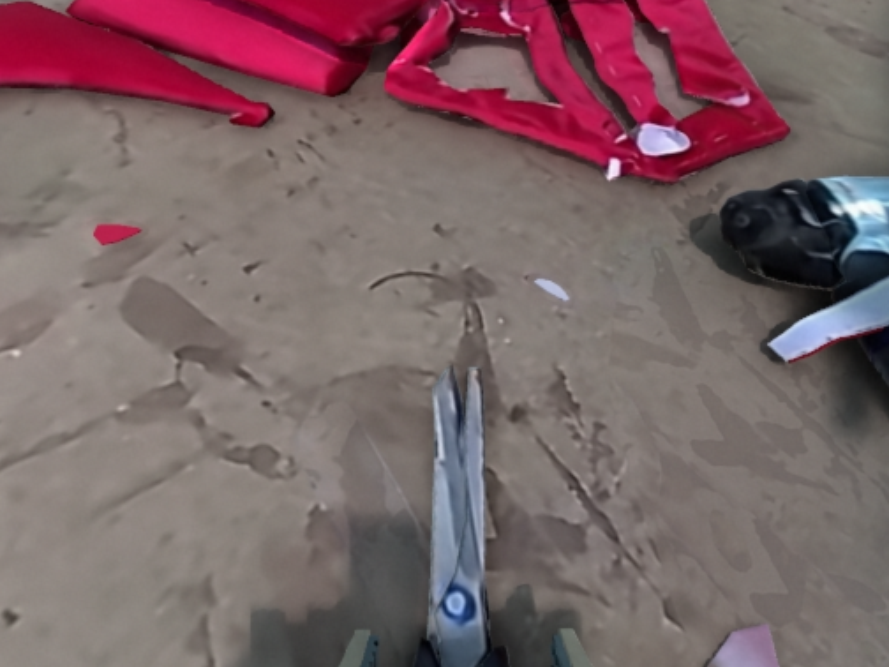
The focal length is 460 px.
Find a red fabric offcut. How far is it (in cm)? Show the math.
Position in the image: (717, 66)
Opposite edges: (384, 89), (760, 89)
Span in pixels = 760 - 384 = 376 px
Real span ≈ 25.8 cm
Depth = focal length * real span / span in pixels = 460 * 25.8 / 376 = 31.6 cm
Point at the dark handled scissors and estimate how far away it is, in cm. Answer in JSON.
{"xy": [463, 657], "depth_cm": 15.7}
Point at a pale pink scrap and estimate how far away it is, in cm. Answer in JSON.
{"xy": [754, 660], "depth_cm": 15.9}
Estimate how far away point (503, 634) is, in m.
0.166
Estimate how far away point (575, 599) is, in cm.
17.1
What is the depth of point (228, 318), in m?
0.231
